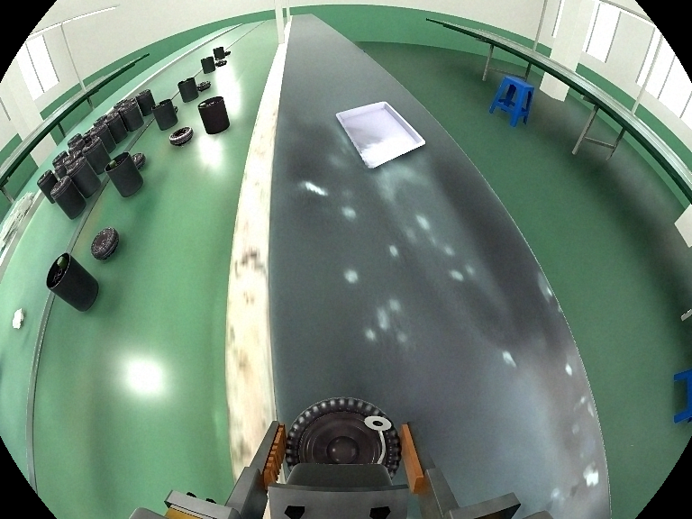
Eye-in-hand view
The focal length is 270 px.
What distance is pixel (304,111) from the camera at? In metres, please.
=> 0.509 metres.
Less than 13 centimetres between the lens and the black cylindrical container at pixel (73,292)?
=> No
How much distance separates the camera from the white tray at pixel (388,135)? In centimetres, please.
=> 44.0 centimetres from the camera.
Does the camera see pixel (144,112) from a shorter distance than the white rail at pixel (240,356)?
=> No
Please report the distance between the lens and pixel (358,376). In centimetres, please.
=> 22.0 centimetres, roughly.
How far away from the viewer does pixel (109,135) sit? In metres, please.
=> 0.508 metres from the camera.
